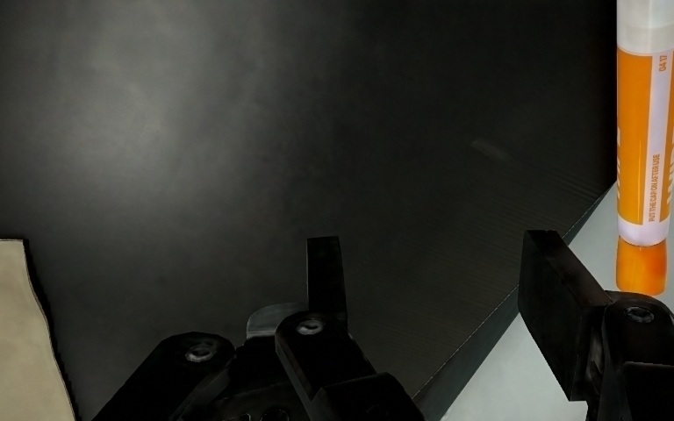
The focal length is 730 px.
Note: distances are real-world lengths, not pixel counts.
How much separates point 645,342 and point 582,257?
132.6cm

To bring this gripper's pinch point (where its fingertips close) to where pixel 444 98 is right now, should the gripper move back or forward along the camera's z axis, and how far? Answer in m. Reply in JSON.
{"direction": "forward", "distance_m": 0.053}

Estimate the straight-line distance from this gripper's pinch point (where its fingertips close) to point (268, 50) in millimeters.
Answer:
83

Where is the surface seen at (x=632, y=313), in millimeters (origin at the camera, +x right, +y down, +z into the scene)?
(52, 18, 128)

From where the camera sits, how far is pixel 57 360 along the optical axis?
0.944 ft

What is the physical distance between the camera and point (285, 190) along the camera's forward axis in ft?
0.802

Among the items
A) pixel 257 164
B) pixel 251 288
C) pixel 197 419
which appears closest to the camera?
pixel 197 419

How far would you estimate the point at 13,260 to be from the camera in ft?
0.822

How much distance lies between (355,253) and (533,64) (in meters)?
0.090

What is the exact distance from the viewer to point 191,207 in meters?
0.246

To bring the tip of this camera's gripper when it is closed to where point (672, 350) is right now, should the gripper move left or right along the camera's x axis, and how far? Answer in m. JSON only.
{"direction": "right", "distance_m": 0.032}

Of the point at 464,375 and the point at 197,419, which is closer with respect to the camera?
the point at 197,419

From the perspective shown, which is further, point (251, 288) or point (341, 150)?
point (251, 288)

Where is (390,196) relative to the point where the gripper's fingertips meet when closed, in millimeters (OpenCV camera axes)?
(-3, -19, 75)

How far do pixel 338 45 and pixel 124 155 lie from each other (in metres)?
0.077

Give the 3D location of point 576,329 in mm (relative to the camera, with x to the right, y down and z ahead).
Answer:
(45, 23, 139)

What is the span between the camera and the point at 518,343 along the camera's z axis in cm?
151.0

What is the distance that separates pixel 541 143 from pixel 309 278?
0.400 ft

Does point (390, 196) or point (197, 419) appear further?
point (390, 196)

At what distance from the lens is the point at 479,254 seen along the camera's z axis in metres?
0.267

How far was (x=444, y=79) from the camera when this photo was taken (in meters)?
0.223

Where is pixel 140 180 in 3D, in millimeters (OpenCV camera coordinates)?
(-64, -10, 238)

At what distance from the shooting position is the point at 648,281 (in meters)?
0.257

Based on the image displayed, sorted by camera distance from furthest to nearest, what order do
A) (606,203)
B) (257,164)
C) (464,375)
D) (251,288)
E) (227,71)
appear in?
(464,375) → (606,203) → (251,288) → (257,164) → (227,71)

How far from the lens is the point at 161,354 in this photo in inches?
4.64

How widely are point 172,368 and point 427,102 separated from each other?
0.453ft
